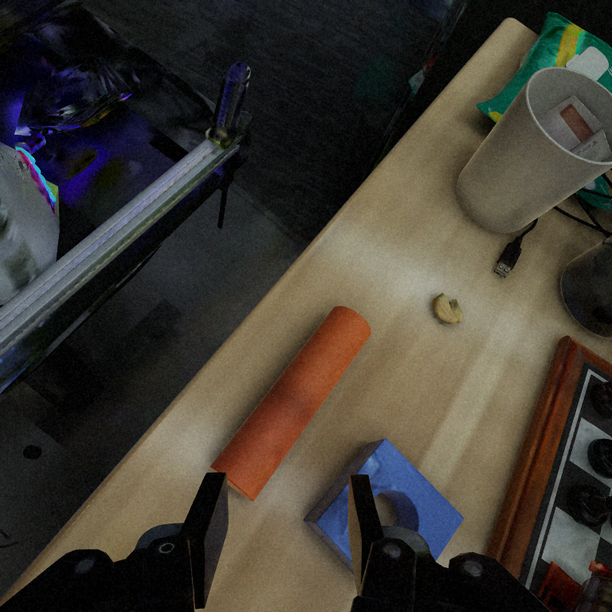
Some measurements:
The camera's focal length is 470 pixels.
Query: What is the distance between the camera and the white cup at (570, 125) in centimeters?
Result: 42.4 centimetres.
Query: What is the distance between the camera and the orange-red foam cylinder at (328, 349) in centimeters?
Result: 33.8 centimetres.
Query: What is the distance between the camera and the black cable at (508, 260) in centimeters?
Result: 44.5 centimetres.
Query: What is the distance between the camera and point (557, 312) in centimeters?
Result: 44.7 centimetres.
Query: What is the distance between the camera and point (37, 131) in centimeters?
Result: 47.7 centimetres.
